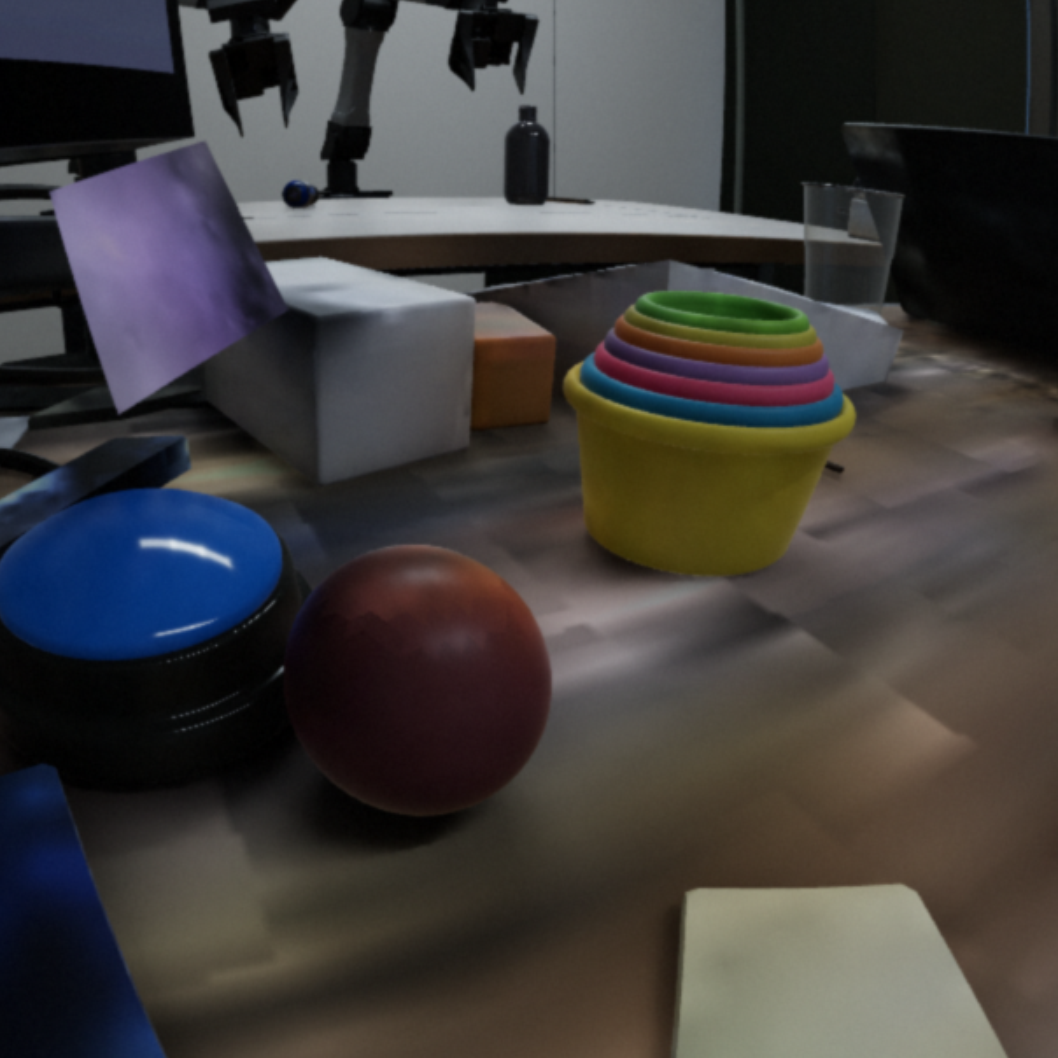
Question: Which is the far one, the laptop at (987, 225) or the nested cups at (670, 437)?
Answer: The farther one is the laptop.

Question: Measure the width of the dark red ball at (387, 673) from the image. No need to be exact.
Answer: Just about 4cm.

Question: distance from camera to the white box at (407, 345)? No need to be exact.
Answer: It's roughly 27cm from the lens.

